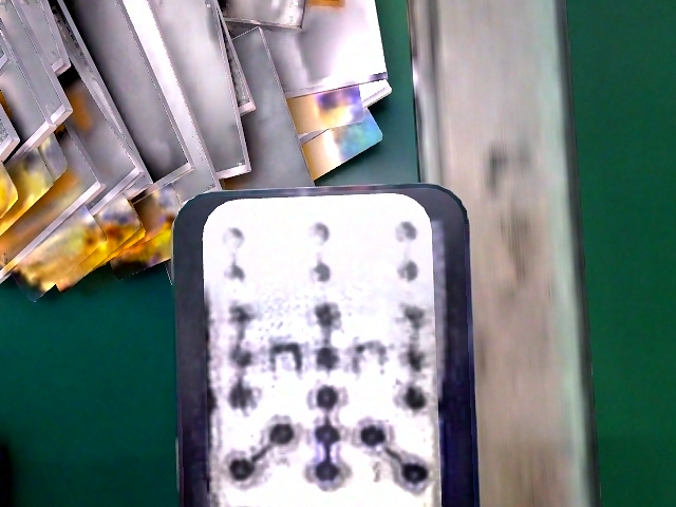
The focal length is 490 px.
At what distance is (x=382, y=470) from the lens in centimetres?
7.6

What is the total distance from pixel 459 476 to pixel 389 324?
0.026m

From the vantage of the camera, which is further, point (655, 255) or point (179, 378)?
point (655, 255)

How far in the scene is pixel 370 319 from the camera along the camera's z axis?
76mm

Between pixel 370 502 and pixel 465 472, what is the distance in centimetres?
1.6

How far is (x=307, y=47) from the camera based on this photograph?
0.138 metres

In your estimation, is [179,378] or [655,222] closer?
[179,378]

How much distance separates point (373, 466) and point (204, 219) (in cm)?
4.7

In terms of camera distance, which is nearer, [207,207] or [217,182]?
[207,207]

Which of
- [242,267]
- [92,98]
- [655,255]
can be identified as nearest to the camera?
[242,267]

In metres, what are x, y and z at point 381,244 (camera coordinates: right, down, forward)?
(0.007, -0.001, 0.077)

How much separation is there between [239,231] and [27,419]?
4.38 inches

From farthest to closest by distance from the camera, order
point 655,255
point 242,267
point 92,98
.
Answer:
point 655,255 → point 92,98 → point 242,267

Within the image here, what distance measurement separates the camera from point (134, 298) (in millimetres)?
144

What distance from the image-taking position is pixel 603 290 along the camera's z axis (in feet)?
0.499

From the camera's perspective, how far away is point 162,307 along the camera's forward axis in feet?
0.471

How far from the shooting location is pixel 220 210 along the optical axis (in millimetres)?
78

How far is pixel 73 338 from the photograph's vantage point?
143 millimetres

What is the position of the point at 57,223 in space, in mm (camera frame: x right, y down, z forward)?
(-73, -8, 126)

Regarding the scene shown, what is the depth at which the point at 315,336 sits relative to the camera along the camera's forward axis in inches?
3.02

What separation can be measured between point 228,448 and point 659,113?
16.1 centimetres

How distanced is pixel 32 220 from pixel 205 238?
0.259ft

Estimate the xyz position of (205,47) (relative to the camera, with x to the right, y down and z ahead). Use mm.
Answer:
(-34, -53, 124)
